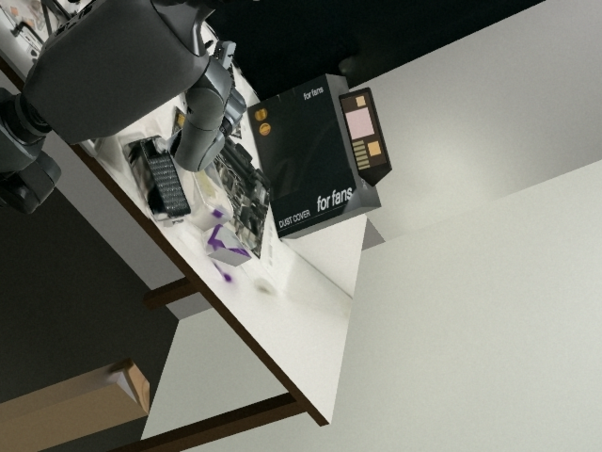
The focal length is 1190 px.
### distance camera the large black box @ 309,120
2.79 m.

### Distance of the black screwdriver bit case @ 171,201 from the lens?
2.41 m.

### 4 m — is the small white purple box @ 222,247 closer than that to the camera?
Yes.

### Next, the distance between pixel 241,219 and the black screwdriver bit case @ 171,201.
0.29 m.

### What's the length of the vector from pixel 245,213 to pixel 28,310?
0.75 m.

